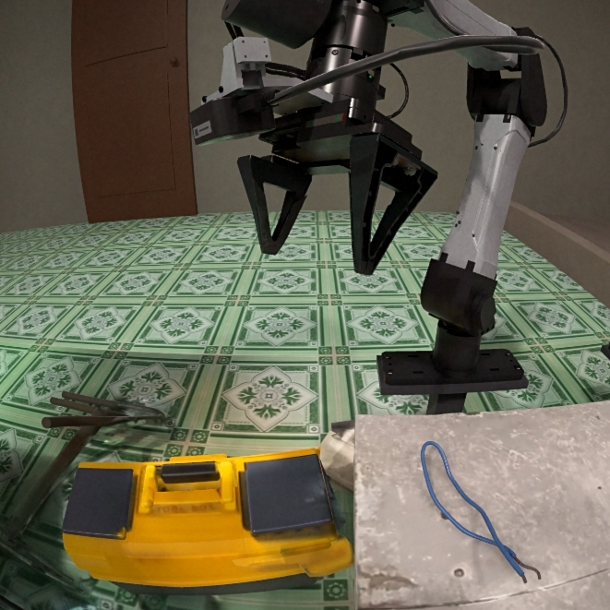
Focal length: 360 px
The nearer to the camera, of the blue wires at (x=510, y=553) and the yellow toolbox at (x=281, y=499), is the blue wires.
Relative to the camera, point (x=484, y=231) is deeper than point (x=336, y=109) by 173 mm.
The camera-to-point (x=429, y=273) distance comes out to 418 mm.
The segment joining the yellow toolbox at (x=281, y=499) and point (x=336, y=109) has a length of 384 mm.
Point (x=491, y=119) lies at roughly 356 mm from the camera.
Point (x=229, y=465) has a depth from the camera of 416 mm.
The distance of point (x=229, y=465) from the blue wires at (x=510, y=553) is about 328 mm.
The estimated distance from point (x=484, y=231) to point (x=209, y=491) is 437 mm.
